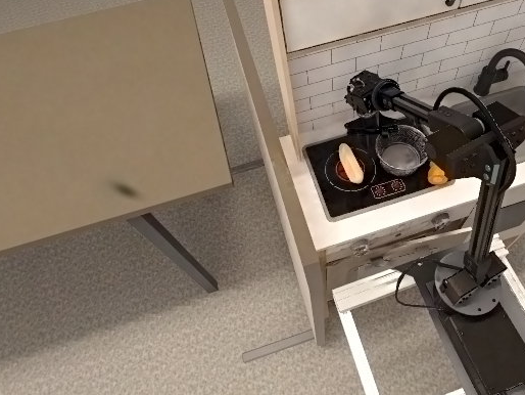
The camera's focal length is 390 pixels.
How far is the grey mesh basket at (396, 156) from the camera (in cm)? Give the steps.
Physical span ≈ 10.0 cm
Edges: (379, 161), (421, 141)
Span in the image = √((421 − 379)² + (161 − 141)²) = 47 px
Depth = focal length × physical span / span in the image = 390 × 10.0 / 47 = 83.0 cm
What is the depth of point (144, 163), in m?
0.879
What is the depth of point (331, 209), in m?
0.790
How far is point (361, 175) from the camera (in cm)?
79.2
